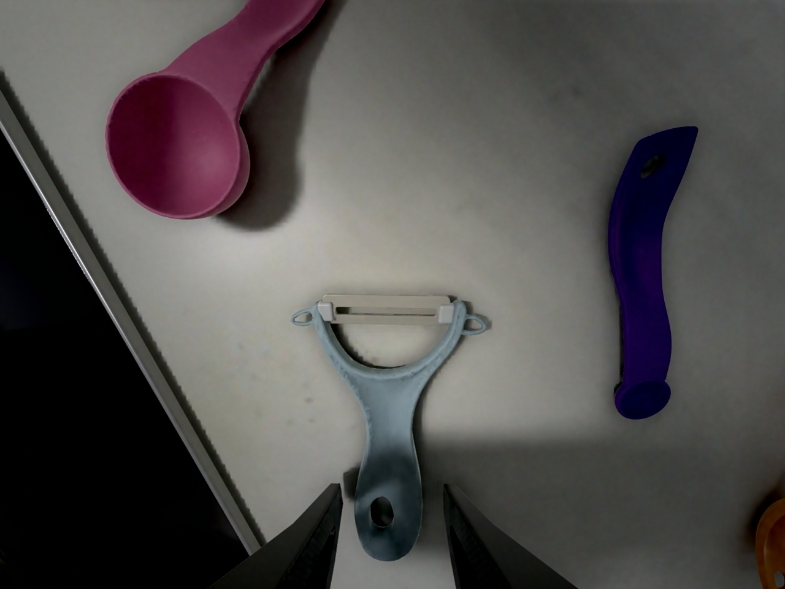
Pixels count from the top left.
Q1. Need to align with pixel <323, 473>: what's my horizontal and vertical correction in centimetres? Roughly is fine.
A1. 3 centimetres left; 1 centimetre up.

Q2. my fingertips and pixel <617, 586>: how far apart in centimetres? Roughly is fine.
A2. About 13 centimetres.

Q3. how far do the fingers have to go forward to get to pixel <230, 485>
(Unit: centimetres) Roughly is fine.
A3. About 1 centimetre.

Q4. Left/right offset of pixel <230, 485> with respect to the end effector in centimetres? Roughly is fine.
A4. 8 centimetres left.

